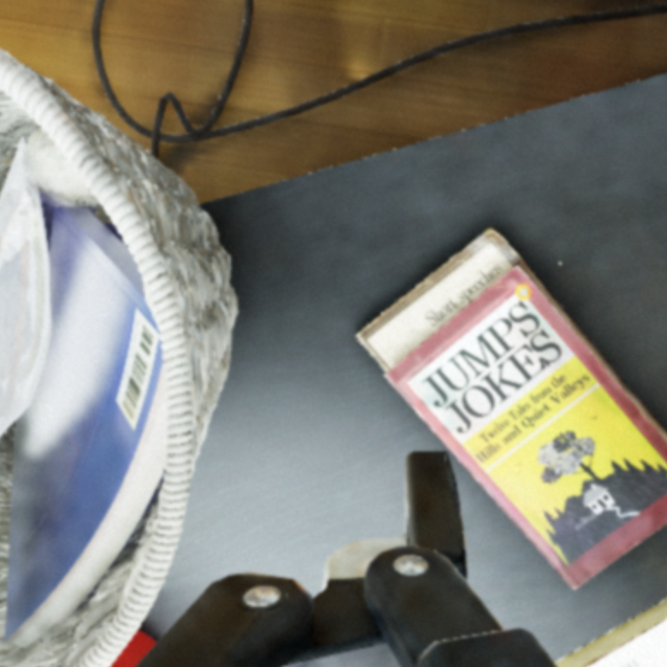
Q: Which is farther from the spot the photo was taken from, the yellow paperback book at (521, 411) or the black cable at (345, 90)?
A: The black cable, it's more distant.
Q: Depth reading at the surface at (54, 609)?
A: It's about 38.8 cm away.
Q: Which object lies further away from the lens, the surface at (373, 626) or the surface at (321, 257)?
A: It would be the surface at (321, 257).
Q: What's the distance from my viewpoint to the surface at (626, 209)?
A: Depth: 55.9 cm.
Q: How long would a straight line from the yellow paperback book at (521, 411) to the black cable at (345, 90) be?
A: About 54.6 cm.
